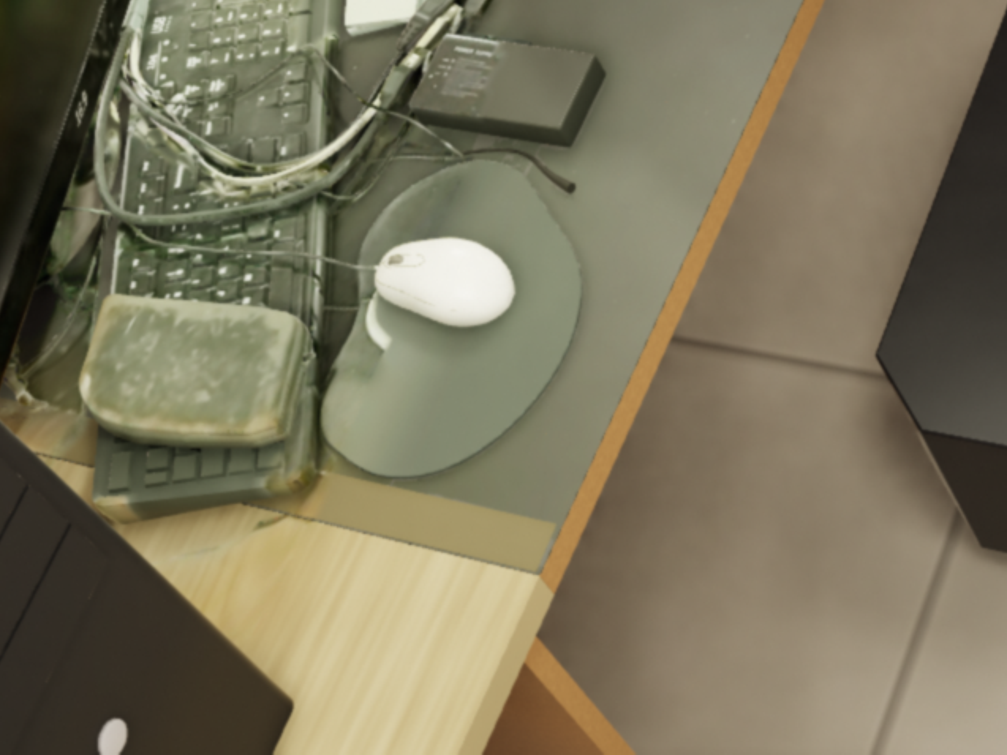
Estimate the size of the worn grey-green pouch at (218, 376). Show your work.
Physical size ≈ 14.9 cm
Edge pixels: (84, 365), (303, 384)
Size in the image = √((303 − 84)² + (384 − 365)²) = 220 px
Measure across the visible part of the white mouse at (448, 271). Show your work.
Physical size ≈ 5.6 cm
Edge pixels: (430, 318), (462, 238)
Size in the image = √((462 − 430)² + (318 − 238)²) = 86 px
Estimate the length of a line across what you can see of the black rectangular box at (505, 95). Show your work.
Physical size ≈ 7.1 cm
Edge pixels: (499, 137), (515, 39)
Size in the image = √((515 − 499)² + (137 − 39)²) = 99 px
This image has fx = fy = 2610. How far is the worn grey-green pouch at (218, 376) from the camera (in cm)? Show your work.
Depth = focal length × physical size / size in the image = 2610 × 14.9 / 220 = 176.8 cm
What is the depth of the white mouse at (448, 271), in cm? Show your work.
Depth = focal length × physical size / size in the image = 2610 × 5.6 / 86 = 170.0 cm
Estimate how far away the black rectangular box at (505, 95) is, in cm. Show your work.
Depth = focal length × physical size / size in the image = 2610 × 7.1 / 99 = 187.2 cm
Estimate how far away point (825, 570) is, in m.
2.362
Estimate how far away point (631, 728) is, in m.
2.342
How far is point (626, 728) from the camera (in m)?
2.344
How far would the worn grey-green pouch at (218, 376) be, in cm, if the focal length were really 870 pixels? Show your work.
Depth = focal length × physical size / size in the image = 870 × 14.9 / 220 = 58.9 cm
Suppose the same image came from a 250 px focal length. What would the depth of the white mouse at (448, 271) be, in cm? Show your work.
Depth = focal length × physical size / size in the image = 250 × 5.6 / 86 = 16.3 cm
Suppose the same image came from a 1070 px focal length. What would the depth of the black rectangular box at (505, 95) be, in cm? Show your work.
Depth = focal length × physical size / size in the image = 1070 × 7.1 / 99 = 76.7 cm
